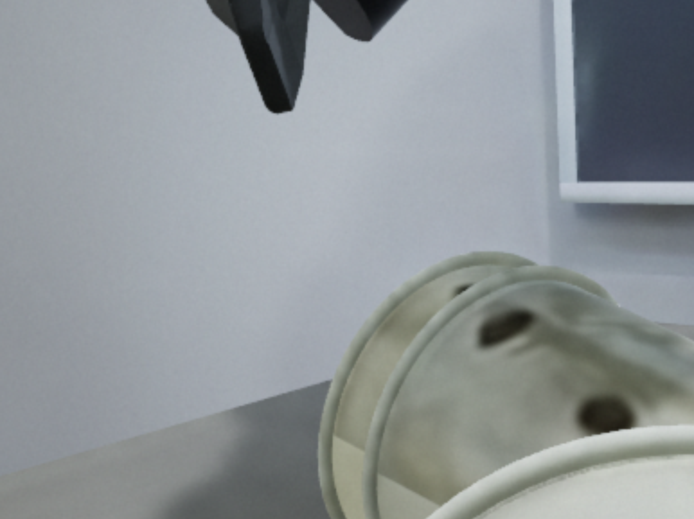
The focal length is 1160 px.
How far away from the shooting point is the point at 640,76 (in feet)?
3.44

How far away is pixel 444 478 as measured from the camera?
215mm

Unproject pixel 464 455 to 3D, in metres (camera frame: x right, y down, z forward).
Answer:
(0.022, 0.036, 0.213)

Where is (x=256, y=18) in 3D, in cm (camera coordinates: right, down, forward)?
(-1.2, -3.1, 15.3)

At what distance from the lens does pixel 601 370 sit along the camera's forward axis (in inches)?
8.14

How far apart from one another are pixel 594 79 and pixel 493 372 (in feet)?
2.97

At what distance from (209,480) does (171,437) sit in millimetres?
55

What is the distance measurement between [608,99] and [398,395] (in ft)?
2.93

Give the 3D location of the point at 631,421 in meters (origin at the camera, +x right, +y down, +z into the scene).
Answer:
(0.048, 0.027, 0.195)

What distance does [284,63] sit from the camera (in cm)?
16.3

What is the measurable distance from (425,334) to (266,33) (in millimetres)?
91

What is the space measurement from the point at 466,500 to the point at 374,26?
1.542 feet

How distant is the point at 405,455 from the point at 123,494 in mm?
152

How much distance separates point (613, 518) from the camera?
0.370 ft

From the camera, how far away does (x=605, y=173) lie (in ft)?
3.56

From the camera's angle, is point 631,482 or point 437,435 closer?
point 631,482

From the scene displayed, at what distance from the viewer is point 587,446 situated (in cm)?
12.2

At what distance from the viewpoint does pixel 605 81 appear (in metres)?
1.07

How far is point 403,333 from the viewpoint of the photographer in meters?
0.24
